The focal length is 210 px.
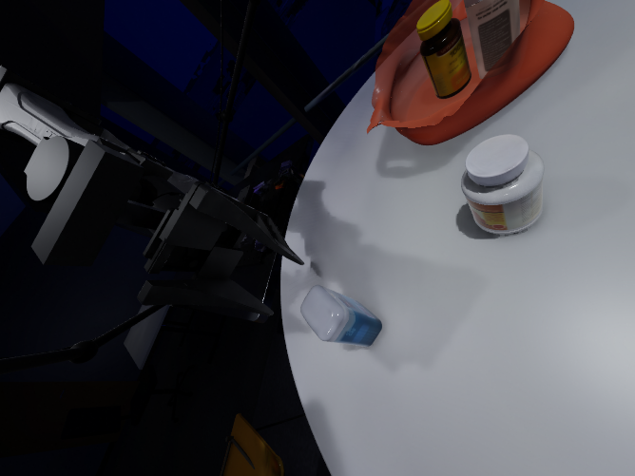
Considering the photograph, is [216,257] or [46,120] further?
[46,120]

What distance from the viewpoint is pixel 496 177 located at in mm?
164

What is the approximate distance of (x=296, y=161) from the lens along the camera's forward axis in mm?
676

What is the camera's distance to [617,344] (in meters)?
0.148

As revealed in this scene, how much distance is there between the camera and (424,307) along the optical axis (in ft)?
0.800

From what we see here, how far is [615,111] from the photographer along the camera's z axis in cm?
20.3

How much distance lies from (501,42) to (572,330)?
13.15 inches

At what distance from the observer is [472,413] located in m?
0.181

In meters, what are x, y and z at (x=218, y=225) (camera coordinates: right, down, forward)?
(-0.100, -0.012, 0.219)

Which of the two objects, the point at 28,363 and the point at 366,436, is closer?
the point at 366,436

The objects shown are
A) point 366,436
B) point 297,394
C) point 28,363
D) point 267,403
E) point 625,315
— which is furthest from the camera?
point 267,403

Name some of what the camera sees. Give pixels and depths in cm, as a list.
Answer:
- white-capped container (319, 314): 22.1 cm
- yellow-capped bottle (444, 49): 29.0 cm

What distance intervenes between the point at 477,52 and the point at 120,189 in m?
0.437

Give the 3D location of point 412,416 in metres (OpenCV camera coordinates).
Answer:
(0.097, 0.183, 0.209)

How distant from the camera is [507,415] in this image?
16.8 centimetres

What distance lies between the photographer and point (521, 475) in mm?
151

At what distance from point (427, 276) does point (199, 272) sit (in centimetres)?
26.3

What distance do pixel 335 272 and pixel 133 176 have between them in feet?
0.914
